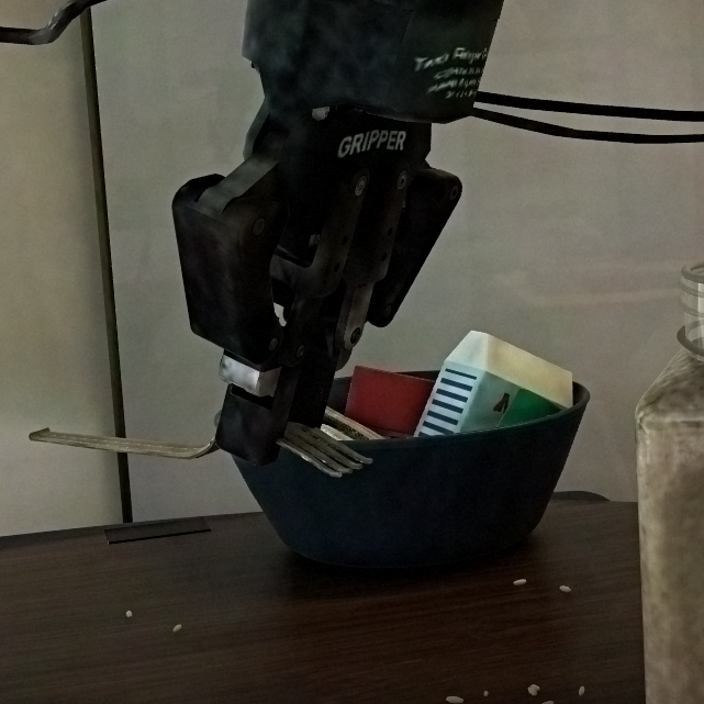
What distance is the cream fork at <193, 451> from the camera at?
0.564 meters

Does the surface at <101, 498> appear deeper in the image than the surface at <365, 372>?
Yep

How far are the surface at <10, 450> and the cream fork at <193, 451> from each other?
1.628 meters

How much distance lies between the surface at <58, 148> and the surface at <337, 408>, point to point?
1.332 meters

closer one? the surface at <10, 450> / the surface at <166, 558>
The surface at <166, 558>

